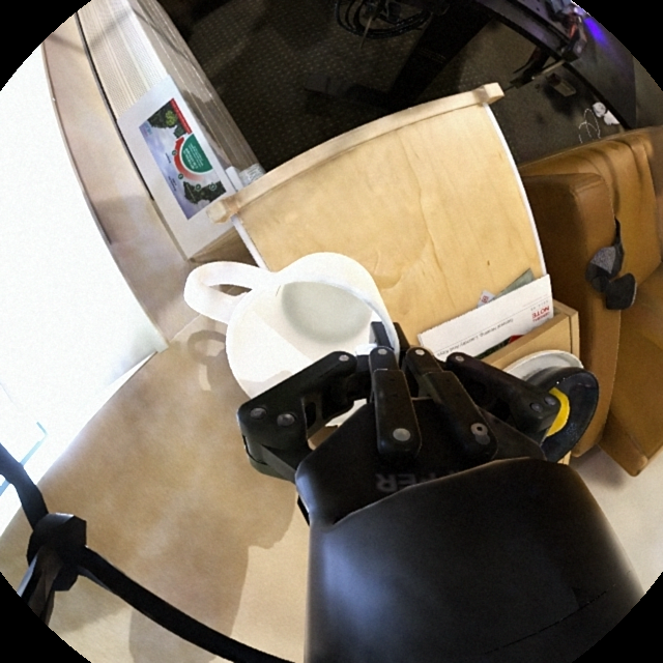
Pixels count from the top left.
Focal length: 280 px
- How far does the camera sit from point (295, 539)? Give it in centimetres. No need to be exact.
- About 31 centimetres from the camera.
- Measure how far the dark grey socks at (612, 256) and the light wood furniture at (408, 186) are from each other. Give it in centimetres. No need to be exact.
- Somewhere around 38 centimetres.
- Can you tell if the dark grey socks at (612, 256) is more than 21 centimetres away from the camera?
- Yep.
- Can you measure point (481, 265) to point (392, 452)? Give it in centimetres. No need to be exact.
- About 32 centimetres apart.
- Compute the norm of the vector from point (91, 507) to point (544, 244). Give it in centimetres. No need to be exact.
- It comes to 69 centimetres.
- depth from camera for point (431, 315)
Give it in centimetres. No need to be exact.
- That's 34 centimetres.
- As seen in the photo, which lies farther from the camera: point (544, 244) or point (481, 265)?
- Point (544, 244) is the more distant one.
